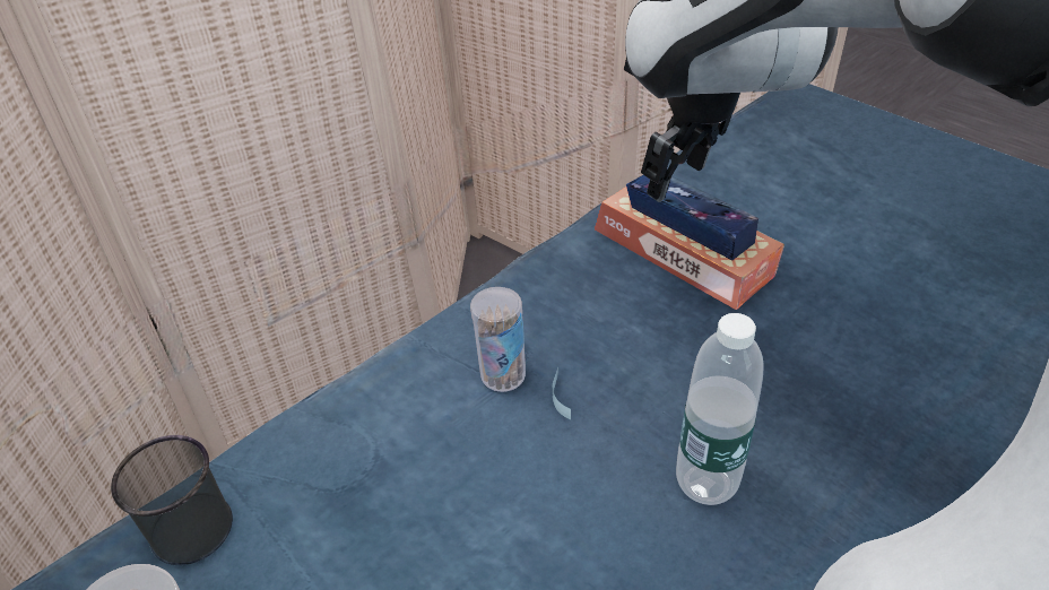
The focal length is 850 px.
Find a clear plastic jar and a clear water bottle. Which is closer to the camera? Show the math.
Clear plastic jar: at (505, 361), depth ≈ 94.2 cm
Clear water bottle: at (728, 414), depth ≈ 74.9 cm
Comparison: 74.9 < 94.2
Closer to the camera: clear water bottle
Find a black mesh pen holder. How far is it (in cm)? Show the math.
Pixel: (188, 511)
Endpoints: (138, 446), (216, 550)
Apparent size = √((216 − 138)² + (550 − 446)²) = 130 px
Real size ≈ 12.9 cm
Distance = focal length × real size ÷ apparent size = 850 × 12.9 ÷ 130 = 84.3 cm
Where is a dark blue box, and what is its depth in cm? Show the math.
Pixel: (721, 228)
Endpoints: (630, 182), (754, 244)
Apparent size = √((754 − 630)² + (244 − 182)²) = 139 px
Real size ≈ 17.7 cm
Distance = focal length × real size ÷ apparent size = 850 × 17.7 ÷ 139 = 108.2 cm
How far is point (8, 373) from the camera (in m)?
1.218
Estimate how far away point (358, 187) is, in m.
1.600
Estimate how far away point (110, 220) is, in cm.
140.2
